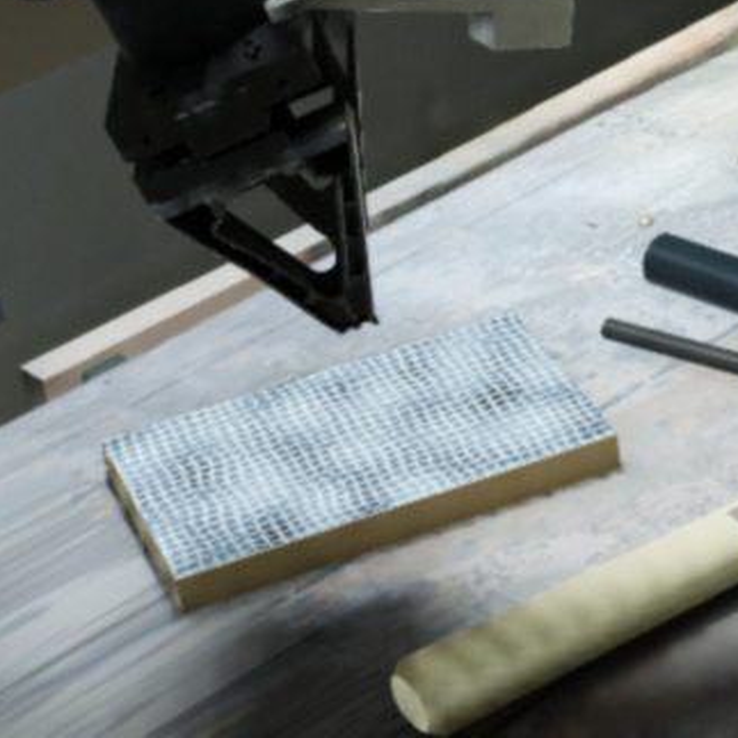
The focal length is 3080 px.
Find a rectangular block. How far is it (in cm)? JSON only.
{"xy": [321, 460], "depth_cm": 107.9}
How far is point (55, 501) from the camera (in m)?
1.10
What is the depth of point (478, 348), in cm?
113.7
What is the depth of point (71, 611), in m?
1.04
